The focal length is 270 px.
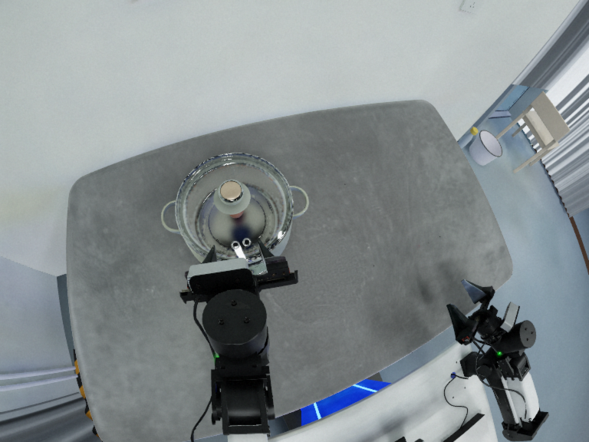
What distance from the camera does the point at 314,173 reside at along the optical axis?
0.732 m

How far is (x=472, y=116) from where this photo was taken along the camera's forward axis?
3.981 feet

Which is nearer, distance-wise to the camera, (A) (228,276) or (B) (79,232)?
(A) (228,276)

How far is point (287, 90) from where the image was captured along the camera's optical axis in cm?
69.6

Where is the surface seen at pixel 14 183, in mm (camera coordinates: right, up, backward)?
(-847, 113, -496)

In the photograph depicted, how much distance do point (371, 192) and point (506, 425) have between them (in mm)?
795

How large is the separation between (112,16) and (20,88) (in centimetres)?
26.4

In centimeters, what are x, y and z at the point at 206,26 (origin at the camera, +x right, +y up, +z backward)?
(-17.8, 39.5, -42.8)

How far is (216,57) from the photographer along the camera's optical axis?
512 mm

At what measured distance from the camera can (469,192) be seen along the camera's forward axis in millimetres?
795

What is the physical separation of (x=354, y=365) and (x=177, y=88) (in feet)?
2.557

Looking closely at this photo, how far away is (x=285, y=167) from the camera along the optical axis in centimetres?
72.7

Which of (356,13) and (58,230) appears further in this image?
(58,230)

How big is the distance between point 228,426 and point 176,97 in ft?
2.172

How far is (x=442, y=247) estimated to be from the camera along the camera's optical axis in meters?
0.703

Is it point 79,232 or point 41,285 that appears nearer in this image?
point 79,232

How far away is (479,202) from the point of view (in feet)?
2.577
